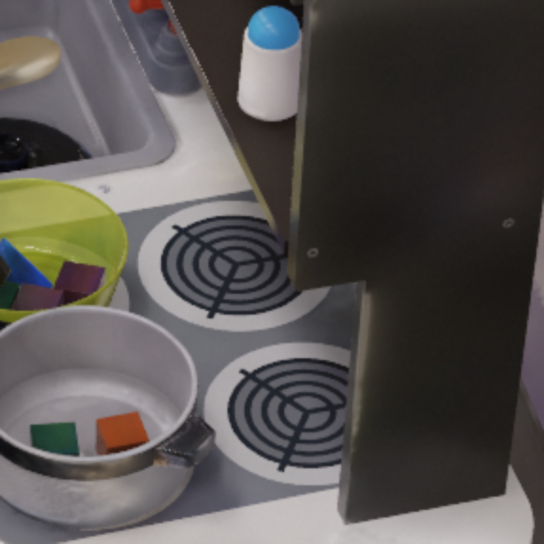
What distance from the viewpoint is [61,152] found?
222.4 centimetres

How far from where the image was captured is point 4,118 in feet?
7.38

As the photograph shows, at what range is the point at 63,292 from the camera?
2000mm

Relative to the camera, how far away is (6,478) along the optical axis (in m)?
1.89

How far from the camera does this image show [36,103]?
90.16 inches

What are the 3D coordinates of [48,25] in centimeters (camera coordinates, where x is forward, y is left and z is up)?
(233.5, 15.1, 16.6)

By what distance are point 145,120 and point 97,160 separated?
0.163ft

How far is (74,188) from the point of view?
204.1cm

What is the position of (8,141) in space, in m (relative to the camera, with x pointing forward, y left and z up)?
(2.207, 0.168, 0.084)

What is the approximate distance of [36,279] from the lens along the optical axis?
2.03 m

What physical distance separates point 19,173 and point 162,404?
0.23m

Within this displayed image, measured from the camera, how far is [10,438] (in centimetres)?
186.1
